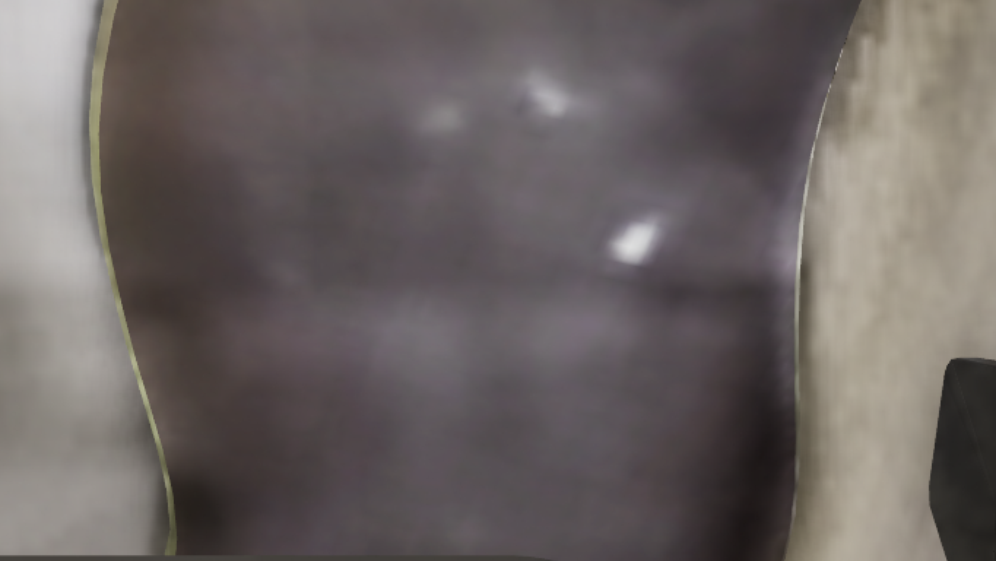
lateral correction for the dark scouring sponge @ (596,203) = right
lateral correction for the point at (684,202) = right
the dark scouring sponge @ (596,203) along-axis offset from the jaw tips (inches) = 1
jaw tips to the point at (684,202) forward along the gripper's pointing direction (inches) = 1
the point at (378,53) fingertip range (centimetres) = 3
